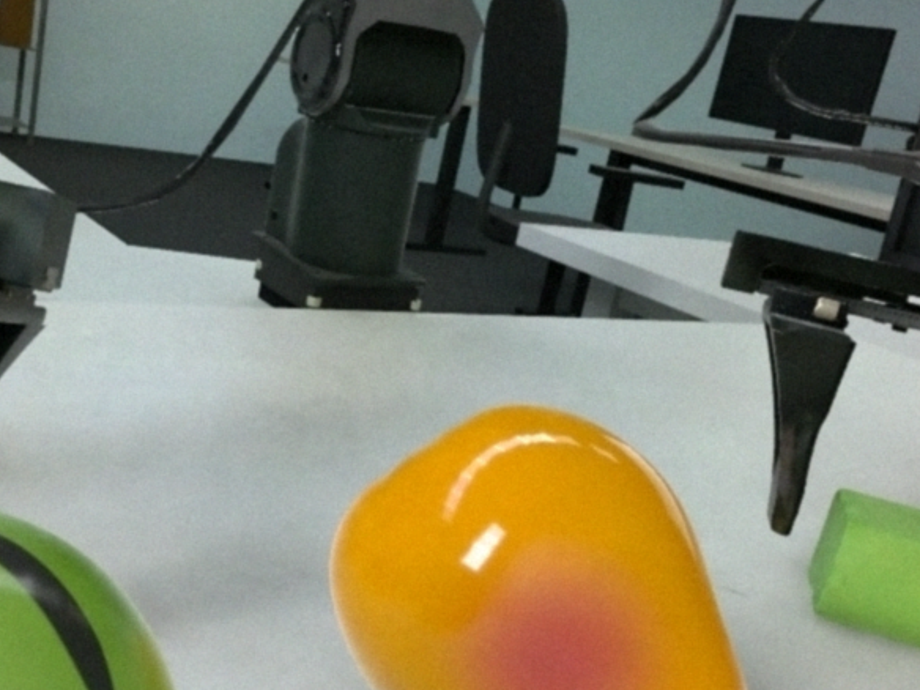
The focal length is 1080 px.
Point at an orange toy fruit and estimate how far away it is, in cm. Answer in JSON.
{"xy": [558, 594], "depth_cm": 20.2}
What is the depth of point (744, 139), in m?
0.278
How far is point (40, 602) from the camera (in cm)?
13.6
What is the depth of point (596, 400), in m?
0.532
